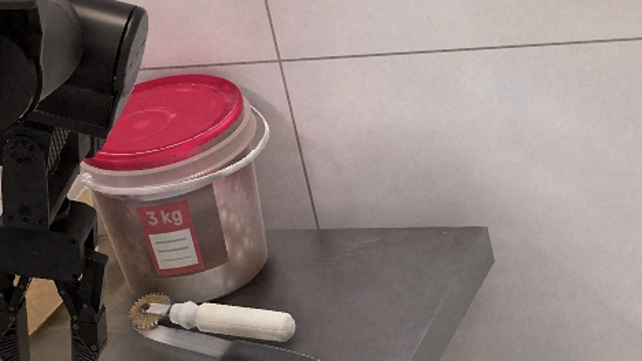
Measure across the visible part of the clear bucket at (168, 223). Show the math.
Actual size ~ 15.2 cm
Opposite edges: (111, 243), (257, 186)
Size in the image = sqrt((257 - 111)**2 + (243 - 186)**2) = 157 px
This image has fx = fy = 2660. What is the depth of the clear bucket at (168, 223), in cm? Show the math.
Depth = focal length * actual size / size in the image = 2660 * 15.2 / 157 = 257.5 cm
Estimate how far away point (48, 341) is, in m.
2.594
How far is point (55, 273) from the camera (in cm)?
225.4
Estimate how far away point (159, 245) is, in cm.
254.4
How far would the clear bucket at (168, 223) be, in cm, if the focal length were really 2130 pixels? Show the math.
Depth = focal length * actual size / size in the image = 2130 * 15.2 / 157 = 206.2 cm
